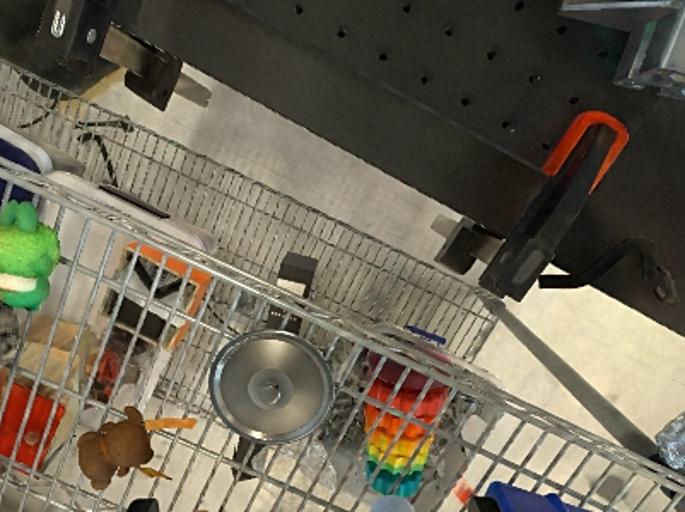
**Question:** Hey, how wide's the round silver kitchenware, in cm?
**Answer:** 9.7 centimetres

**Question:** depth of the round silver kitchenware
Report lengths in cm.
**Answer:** 34.6 centimetres

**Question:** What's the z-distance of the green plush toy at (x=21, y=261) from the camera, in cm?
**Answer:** 31.1 centimetres

